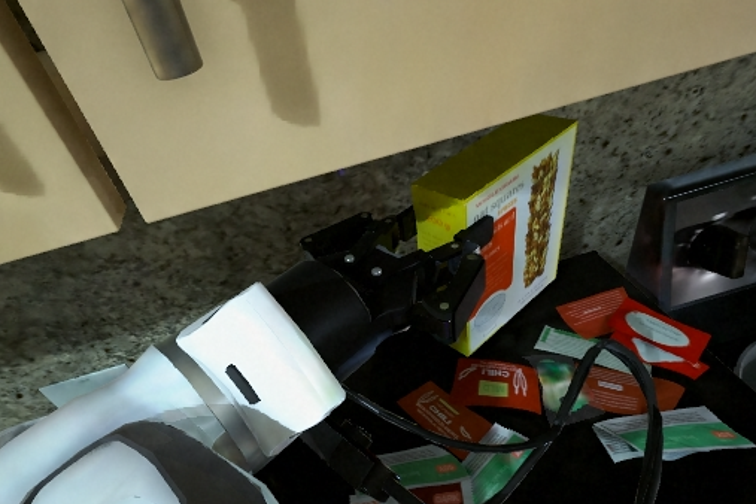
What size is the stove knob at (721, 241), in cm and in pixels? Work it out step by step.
True size ≈ 5.2 cm
Edge pixels: (713, 272), (726, 225)
Apparent size = √((726 − 713)² + (272 − 225)²) = 49 px
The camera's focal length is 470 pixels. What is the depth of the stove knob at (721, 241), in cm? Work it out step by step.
Depth = focal length × true size ÷ apparent size = 470 × 5.2 ÷ 49 = 49.9 cm
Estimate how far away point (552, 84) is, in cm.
16.1
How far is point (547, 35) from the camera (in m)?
0.150
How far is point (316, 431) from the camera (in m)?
0.291
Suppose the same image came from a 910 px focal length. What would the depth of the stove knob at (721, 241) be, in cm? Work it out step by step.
Depth = focal length × true size ÷ apparent size = 910 × 5.2 ÷ 49 = 96.6 cm
